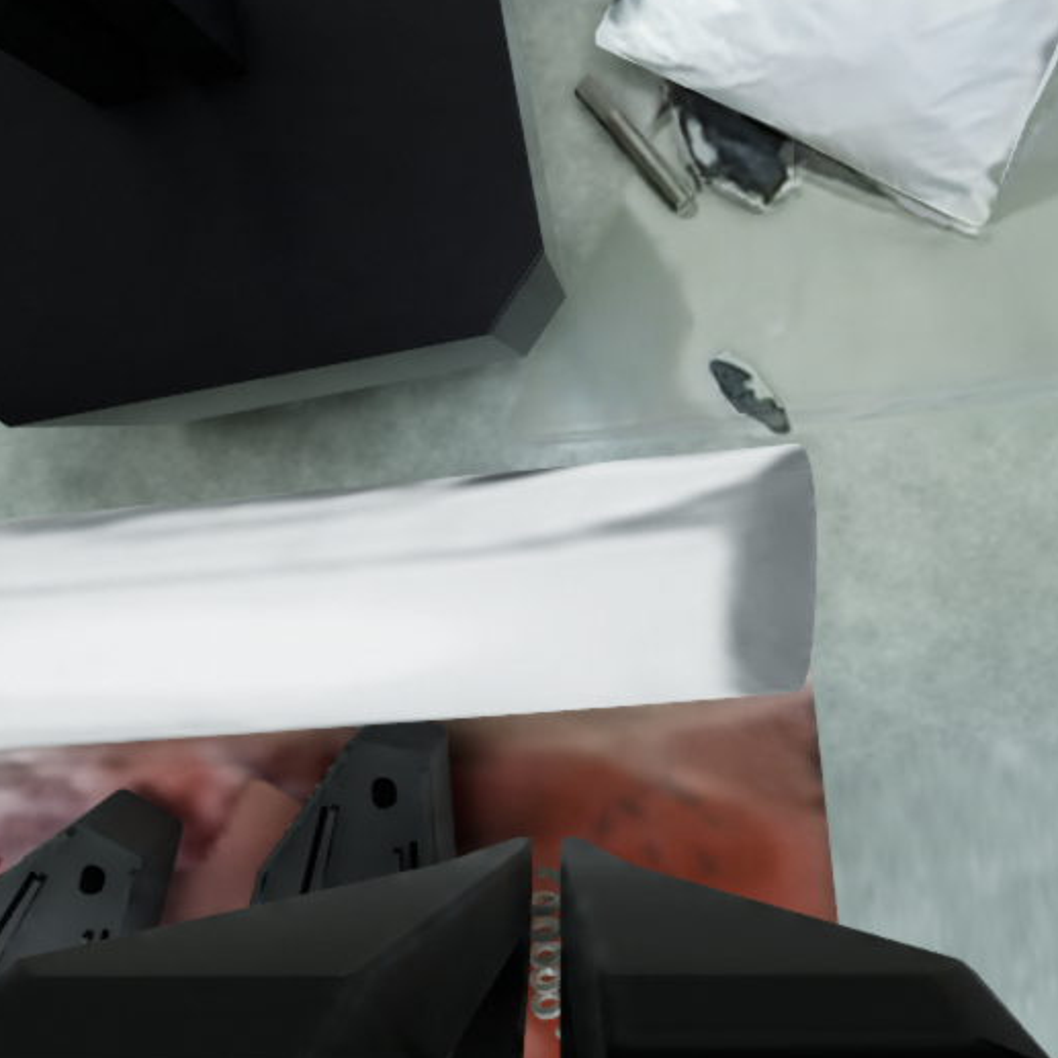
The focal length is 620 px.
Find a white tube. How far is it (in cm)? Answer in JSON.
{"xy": [39, 664], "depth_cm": 10.0}
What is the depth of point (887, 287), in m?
0.769
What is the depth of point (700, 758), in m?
0.108
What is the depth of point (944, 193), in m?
0.674
